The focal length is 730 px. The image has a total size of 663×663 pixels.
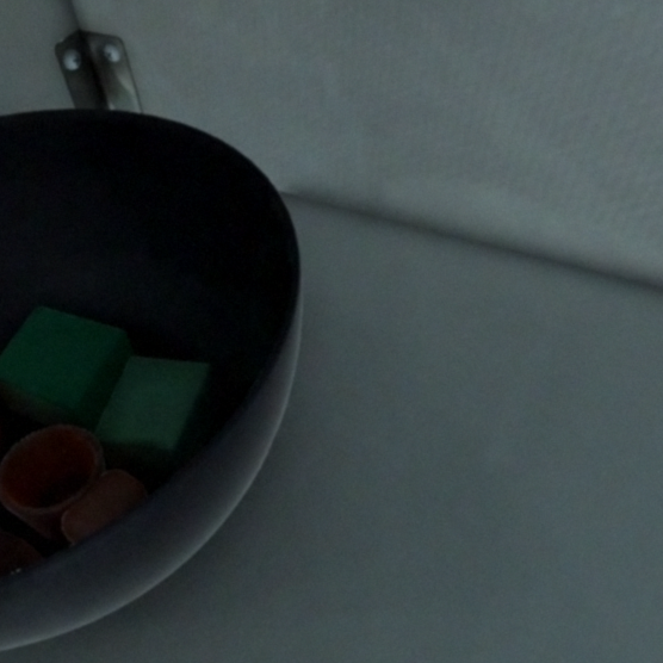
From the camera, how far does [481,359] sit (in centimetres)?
24.4

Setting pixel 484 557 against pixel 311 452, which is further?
pixel 311 452

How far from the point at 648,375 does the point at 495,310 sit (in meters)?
0.053

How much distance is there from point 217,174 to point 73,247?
0.069 meters

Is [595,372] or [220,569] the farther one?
[595,372]

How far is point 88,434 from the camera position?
0.665 feet

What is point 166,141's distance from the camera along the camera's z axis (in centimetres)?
22.8

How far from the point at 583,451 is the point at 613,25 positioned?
4.77 inches

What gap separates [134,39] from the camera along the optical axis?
290 millimetres

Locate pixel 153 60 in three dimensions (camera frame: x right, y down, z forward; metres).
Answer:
(-0.071, -0.108, 0.293)

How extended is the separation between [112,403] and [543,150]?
0.524 ft

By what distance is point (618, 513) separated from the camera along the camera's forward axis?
20.5 cm

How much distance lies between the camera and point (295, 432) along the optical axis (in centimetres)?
22.9

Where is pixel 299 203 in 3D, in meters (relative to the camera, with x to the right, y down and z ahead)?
(-0.013, -0.053, 0.306)

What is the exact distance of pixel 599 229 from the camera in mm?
256

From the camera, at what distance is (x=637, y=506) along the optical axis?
20.6cm

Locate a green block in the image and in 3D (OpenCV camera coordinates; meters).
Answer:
(162,425), at (-0.048, 0.027, 0.207)

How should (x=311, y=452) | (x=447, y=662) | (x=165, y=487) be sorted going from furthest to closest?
(x=311, y=452) → (x=447, y=662) → (x=165, y=487)
